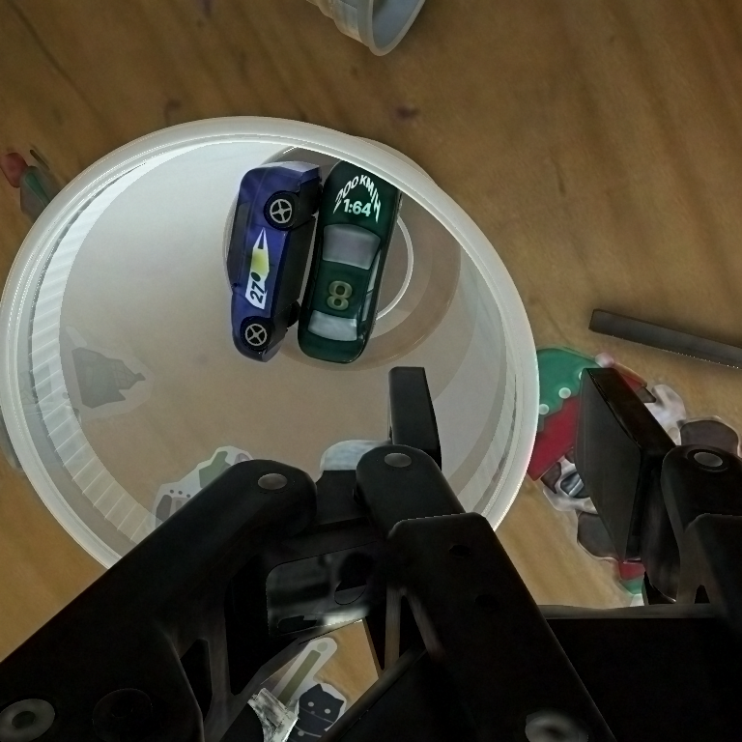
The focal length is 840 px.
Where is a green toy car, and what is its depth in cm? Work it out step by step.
Location: (342, 335)
Endpoints: (312, 255), (383, 271)
Size in the image = sqrt((383 - 312)**2 + (271 - 255)**2) = 73 px
Actual size ~ 2.5 cm
Distance = focal length * actual size / size in the image = 840 * 2.5 / 73 = 28.8 cm
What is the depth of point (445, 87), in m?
0.283
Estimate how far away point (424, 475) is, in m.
0.119
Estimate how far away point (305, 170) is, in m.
0.272
